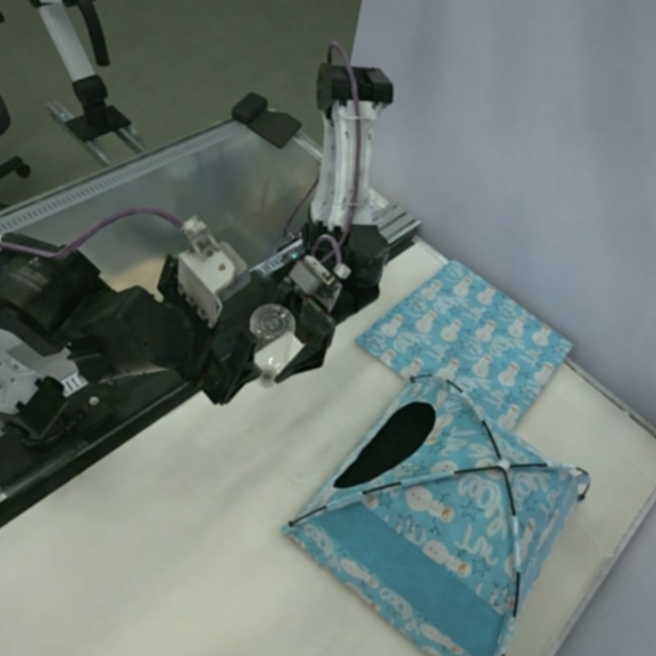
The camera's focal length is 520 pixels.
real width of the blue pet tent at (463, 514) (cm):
34.0
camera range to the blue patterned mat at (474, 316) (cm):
112.6
